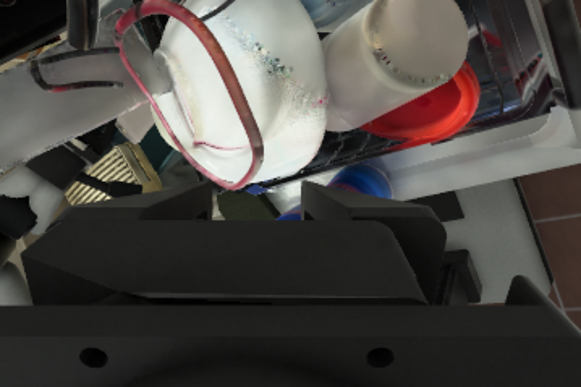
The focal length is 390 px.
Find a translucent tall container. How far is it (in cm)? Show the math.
Pixel: (434, 33)
Opposite edges: (325, 82), (462, 13)
Size in the image = sqrt((462 - 325)^2 + (82 - 13)^2) = 153 px
Actual size: about 8.5 cm
Depth = focal length * actual size / size in the image = 390 * 8.5 / 153 = 21.7 cm
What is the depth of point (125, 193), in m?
0.524
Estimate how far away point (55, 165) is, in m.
0.479
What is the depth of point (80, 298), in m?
0.070
